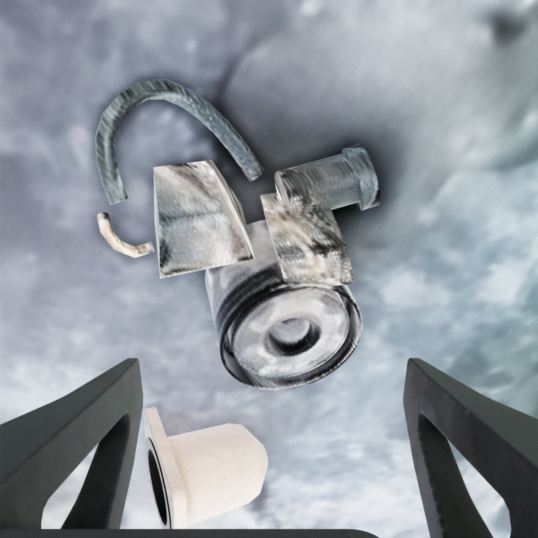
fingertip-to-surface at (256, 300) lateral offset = Left by 0.5 centimetres.
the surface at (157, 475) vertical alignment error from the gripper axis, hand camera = Down by 8.2 centimetres.
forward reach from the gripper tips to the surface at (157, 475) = 4.7 centimetres.
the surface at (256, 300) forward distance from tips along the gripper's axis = 1.5 centimetres.
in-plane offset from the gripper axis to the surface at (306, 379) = Right by 1.1 centimetres, down by 2.1 centimetres.
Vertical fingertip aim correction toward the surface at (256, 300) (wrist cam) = Up.
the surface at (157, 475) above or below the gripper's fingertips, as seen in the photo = Below.
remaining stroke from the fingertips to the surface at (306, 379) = 2.7 centimetres.
